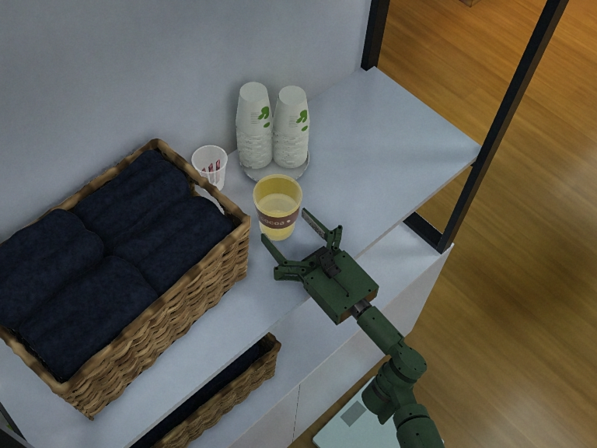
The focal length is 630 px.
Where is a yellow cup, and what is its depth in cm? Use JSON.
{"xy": [277, 197], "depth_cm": 118.1}
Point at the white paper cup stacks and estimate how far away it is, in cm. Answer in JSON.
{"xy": [255, 110], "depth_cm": 114.1}
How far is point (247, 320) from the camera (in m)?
1.102
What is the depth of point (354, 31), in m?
1.336
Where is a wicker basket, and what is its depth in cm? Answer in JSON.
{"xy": [256, 373], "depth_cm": 130.7}
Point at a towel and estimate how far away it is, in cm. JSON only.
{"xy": [127, 191], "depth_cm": 100.7}
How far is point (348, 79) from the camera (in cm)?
142.9
